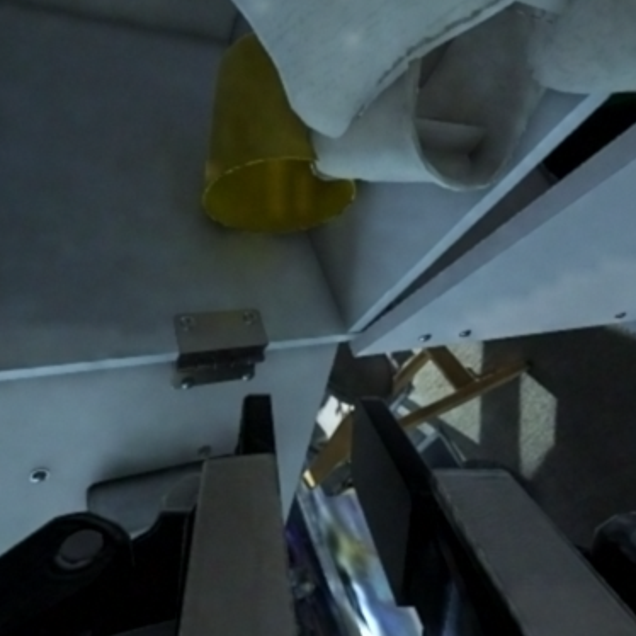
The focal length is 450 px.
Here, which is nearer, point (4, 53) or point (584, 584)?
point (584, 584)

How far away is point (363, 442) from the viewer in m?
0.10

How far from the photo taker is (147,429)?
225 mm

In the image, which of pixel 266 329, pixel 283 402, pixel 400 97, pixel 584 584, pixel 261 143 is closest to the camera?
pixel 584 584

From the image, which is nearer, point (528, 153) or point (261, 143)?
point (528, 153)

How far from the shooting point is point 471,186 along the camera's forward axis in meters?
0.15

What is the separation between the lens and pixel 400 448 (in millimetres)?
84

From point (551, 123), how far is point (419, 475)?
0.417 feet

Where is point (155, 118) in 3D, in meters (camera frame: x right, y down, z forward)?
(-0.107, -0.129, 0.271)

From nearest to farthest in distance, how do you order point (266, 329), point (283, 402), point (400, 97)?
point (400, 97) → point (266, 329) → point (283, 402)

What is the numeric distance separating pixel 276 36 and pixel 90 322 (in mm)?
137

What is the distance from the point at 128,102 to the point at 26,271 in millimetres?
144

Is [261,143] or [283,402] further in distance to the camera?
[283,402]

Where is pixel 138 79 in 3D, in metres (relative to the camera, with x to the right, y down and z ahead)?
(-0.124, -0.162, 0.283)

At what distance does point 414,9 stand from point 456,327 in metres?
0.17

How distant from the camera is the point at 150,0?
304 mm

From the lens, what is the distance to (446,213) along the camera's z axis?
0.19m

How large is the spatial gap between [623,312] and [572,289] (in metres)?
0.13

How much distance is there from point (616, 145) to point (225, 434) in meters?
0.22

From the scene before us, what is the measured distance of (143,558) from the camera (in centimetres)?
5.8

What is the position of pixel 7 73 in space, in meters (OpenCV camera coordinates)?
(-0.185, -0.145, 0.235)

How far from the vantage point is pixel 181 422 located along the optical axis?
0.769ft

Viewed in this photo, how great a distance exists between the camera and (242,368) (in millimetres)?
235
